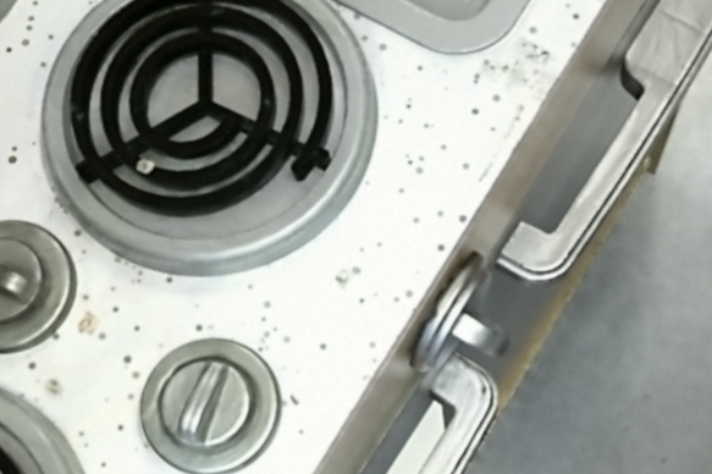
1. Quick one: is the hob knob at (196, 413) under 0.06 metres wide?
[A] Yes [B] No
A
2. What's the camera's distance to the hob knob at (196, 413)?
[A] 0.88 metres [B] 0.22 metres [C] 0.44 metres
C
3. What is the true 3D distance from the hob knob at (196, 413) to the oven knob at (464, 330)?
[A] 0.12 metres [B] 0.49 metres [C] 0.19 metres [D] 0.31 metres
A
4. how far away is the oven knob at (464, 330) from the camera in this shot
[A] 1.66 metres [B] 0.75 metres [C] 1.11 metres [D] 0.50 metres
D
